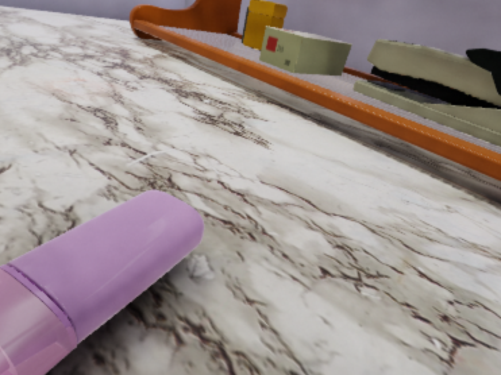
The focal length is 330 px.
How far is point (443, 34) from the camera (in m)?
0.42
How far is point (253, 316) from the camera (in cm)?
9.1
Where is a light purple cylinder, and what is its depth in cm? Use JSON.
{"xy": [114, 269], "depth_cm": 7.1}
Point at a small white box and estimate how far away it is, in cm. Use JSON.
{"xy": [308, 54], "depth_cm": 32.5}
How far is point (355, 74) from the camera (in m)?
0.40
